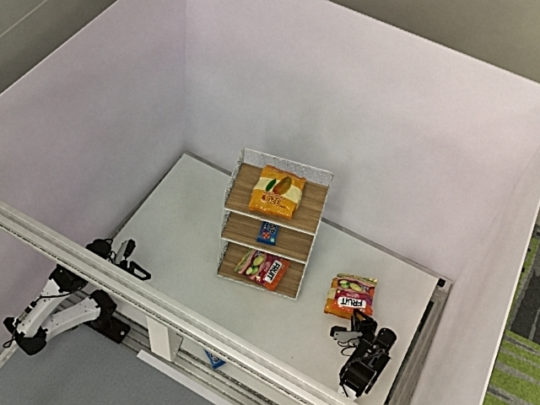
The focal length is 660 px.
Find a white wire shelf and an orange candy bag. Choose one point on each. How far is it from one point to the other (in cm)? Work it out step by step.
White wire shelf: at (290, 227), depth ~ 201.3 cm
Orange candy bag: at (276, 197), depth ~ 198.9 cm
Offset across the image ~ 10.1 cm
Depth offset = 201.3 - 198.9 = 2.4 cm
Distance = sqrt(offset across the image**2 + depth offset**2) = sqrt(10.1**2 + 2.4**2) = 10.4 cm
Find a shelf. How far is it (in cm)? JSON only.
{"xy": [230, 255], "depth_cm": 240.1}
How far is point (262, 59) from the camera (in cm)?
213.3
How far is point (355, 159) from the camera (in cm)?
224.2
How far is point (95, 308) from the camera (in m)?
2.069
